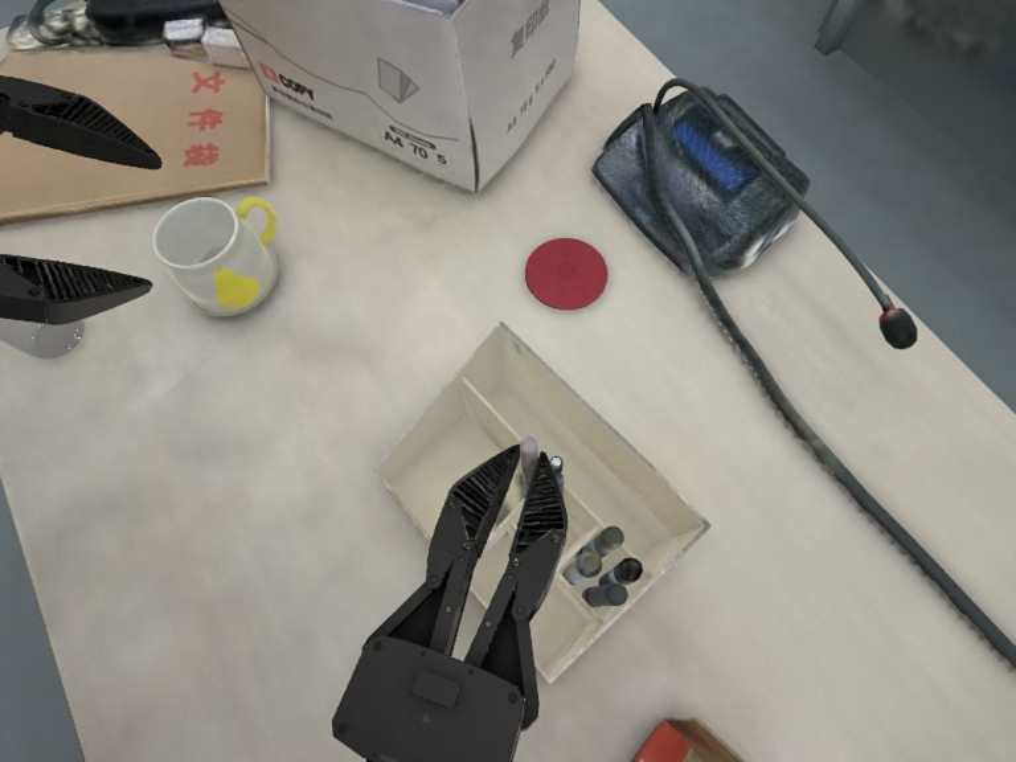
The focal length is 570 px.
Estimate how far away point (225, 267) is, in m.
0.552
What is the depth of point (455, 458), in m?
0.551
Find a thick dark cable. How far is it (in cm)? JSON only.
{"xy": [766, 382], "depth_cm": 56.7}
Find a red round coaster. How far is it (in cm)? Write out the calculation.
Pixel: (562, 287)
Endpoints: (525, 274), (608, 274)
Size in the image = 608 - 525 = 83 px
Real size ≈ 9.1 cm
Distance from the camera = focal length * real size / size in the image = 570 * 9.1 / 83 = 62.5 cm
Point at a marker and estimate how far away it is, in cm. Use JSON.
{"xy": [580, 572], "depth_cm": 37.2}
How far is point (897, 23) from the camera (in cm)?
162.6
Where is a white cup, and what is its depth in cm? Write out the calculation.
Pixel: (233, 259)
Endpoints: (213, 198), (216, 316)
Size in the image = sqrt((216 - 213)^2 + (316 - 198)^2) = 118 px
Real size ≈ 11.9 cm
Distance from the camera = focal length * real size / size in the image = 570 * 11.9 / 118 = 57.5 cm
